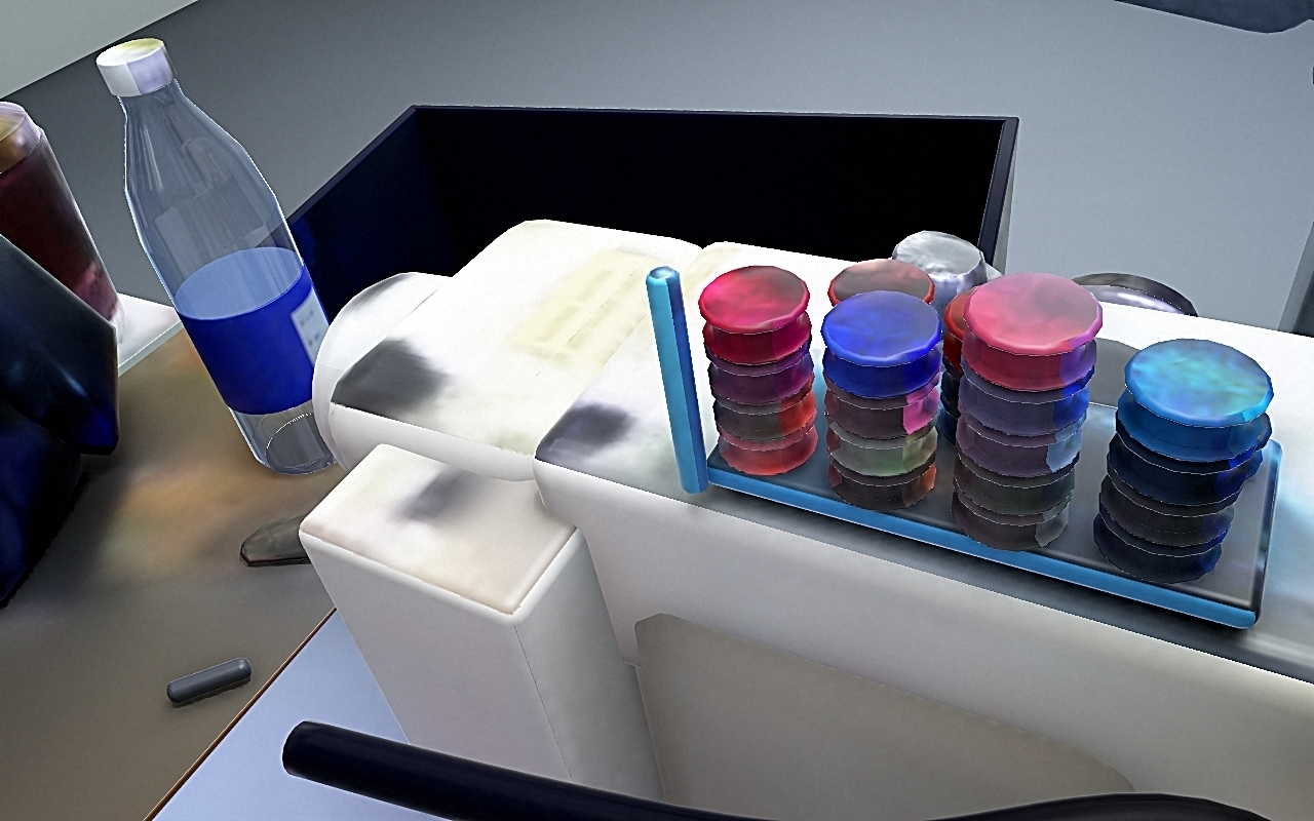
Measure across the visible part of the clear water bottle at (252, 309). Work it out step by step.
Actual span ~ 20.9 cm
Endpoints: (145, 94), (330, 464)
Span in the image = sqrt((330 - 145)**2 + (464 - 94)**2) = 414 px
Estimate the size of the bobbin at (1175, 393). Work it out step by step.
Actual span ~ 2.1 cm
Endpoints: (1125, 376), (1261, 422)
Span in the image = sqrt((1261 - 1125)**2 + (422 - 376)**2) = 144 px
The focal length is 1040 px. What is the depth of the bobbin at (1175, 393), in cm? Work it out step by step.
Distance = focal length * actual span / span in the image = 1040 * 2.1 / 144 = 15.2 cm
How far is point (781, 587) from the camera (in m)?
0.210
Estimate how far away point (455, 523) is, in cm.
23.6
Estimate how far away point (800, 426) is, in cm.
19.2
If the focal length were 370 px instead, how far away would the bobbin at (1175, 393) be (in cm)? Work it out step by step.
Distance = focal length * actual span / span in the image = 370 * 2.1 / 144 = 5.4 cm
